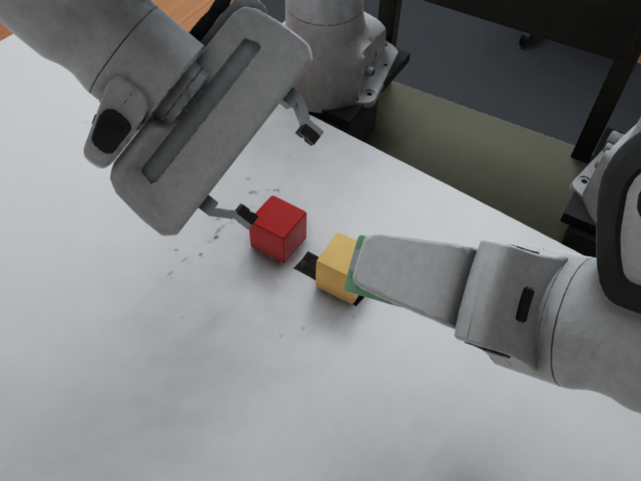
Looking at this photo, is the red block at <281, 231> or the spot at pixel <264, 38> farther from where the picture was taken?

That would be the red block at <281, 231>.

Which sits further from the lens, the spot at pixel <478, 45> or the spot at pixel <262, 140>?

It would be the spot at pixel <478, 45>.

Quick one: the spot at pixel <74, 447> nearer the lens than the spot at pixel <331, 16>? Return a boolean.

true

